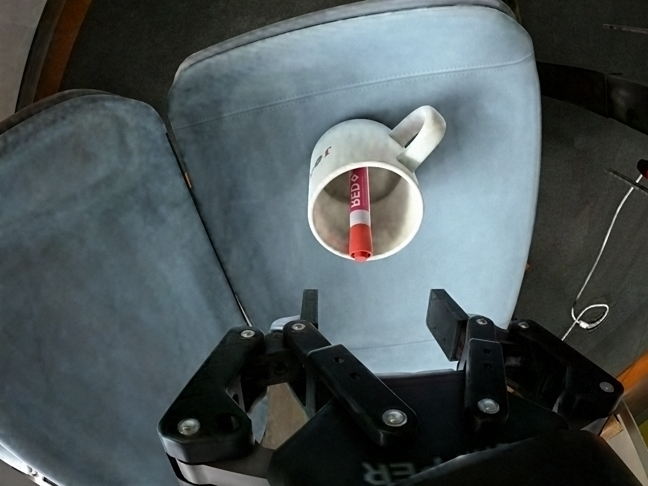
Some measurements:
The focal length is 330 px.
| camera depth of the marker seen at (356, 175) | 27.7 centimetres |
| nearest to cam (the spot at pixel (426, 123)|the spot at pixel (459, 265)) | The spot at pixel (426, 123) |
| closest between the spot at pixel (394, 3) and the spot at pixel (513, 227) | The spot at pixel (394, 3) |
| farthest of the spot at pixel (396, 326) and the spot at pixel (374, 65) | The spot at pixel (396, 326) |
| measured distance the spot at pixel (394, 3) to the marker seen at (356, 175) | 15.4 centimetres |
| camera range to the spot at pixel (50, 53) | 70.7 centimetres |
